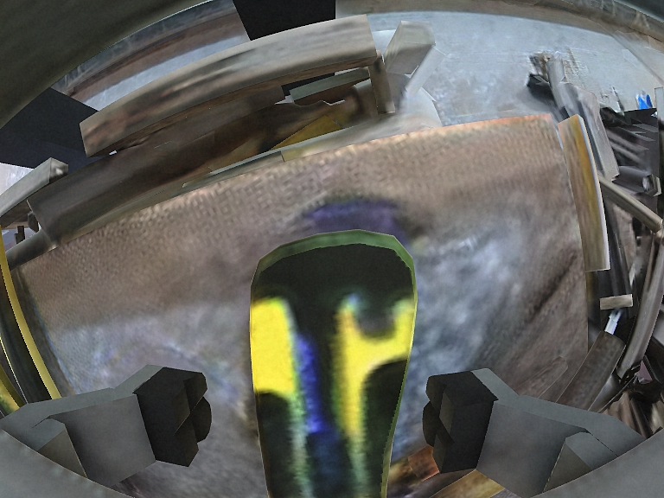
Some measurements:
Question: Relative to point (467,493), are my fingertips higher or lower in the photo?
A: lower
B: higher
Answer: B

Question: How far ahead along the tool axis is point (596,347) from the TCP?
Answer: 0.9 cm

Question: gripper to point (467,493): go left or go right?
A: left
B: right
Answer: B

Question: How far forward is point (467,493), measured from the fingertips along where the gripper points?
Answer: 0.6 cm

